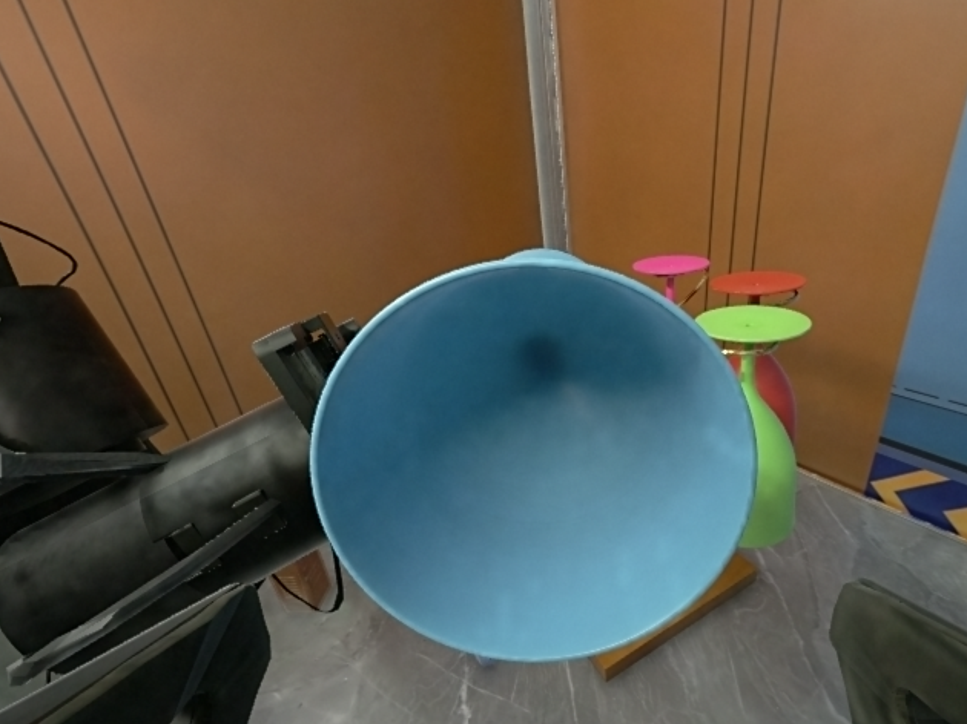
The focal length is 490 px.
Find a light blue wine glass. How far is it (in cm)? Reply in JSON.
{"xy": [576, 488], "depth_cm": 15.6}
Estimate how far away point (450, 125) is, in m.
0.794
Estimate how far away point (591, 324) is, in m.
0.167
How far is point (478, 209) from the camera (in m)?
0.870
